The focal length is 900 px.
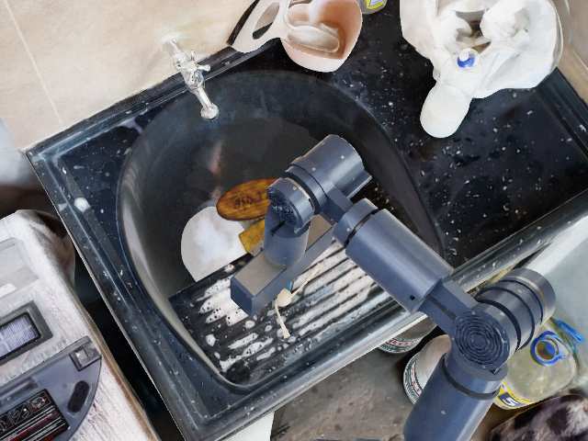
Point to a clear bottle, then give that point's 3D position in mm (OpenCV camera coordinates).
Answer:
(459, 84), at (231, -190, 1254)

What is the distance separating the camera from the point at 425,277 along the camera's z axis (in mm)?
1005

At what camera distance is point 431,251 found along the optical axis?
1030 millimetres

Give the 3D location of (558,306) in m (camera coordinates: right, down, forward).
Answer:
(0.589, 0.192, 2.007)

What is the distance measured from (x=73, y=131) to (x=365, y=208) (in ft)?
1.751

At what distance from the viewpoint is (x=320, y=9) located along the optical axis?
4.735ft

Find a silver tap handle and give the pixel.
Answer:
(192, 68)

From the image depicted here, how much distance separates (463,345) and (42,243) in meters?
0.689

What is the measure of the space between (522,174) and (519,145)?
0.048 m

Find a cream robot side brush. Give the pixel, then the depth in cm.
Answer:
(281, 302), 135.2 cm

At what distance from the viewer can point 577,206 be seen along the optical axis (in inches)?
54.56

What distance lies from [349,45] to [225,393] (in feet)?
1.891

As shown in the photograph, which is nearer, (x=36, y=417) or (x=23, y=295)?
(x=36, y=417)

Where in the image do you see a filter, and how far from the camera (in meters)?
(28, 329), 1.314 meters

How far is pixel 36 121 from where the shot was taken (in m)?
1.292

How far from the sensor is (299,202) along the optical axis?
3.448 feet

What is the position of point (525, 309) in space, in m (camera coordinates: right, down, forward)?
(0.263, 0.101, 1.023)

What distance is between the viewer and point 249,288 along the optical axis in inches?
46.64

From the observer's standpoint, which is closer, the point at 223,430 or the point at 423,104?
the point at 223,430

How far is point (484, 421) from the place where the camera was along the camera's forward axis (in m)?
2.195
